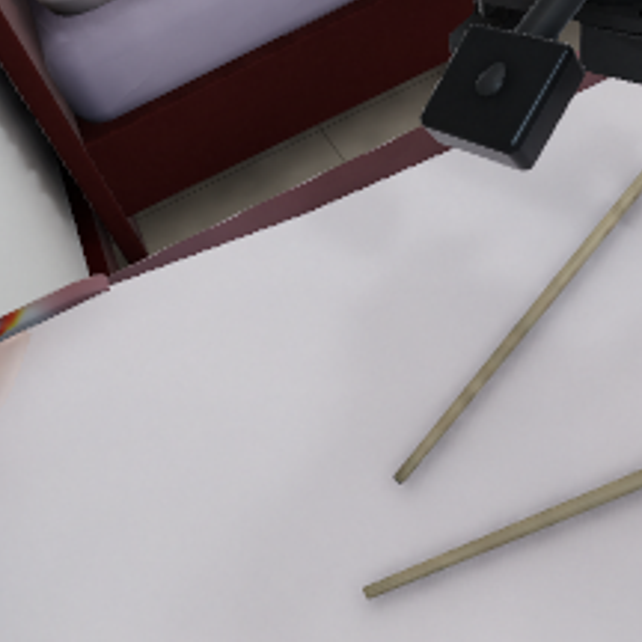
Tell me how far into the scene the point at x=456, y=355 sits, measured from the camera. In cm, please.
=> 41.9
How much distance separates the camera from the wooden chopstick at x=637, y=191, in cm?
=> 44.7
Which is nearer to us in this shot, the point at x=408, y=411 or the point at x=25, y=78?
=> point at x=408, y=411
Distance from camera: which is greater, the point at x=280, y=355 or the point at x=527, y=592?
=> point at x=280, y=355
Quick one: depth of the point at x=266, y=352, in cm?
=> 44.8
